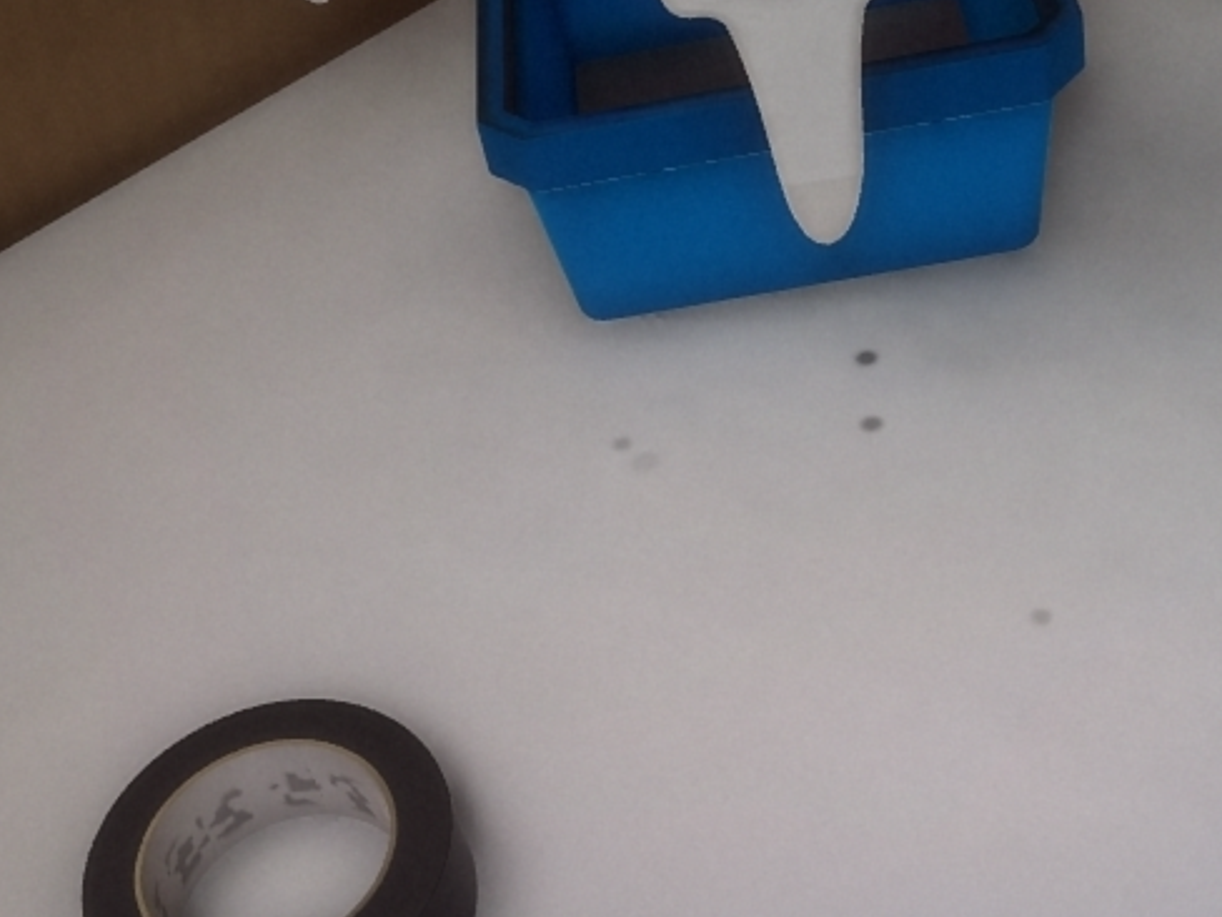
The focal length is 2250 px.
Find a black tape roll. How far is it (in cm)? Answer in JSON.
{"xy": [251, 772], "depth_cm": 36.6}
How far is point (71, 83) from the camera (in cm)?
51.3
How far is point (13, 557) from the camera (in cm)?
43.7
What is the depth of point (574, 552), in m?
0.408
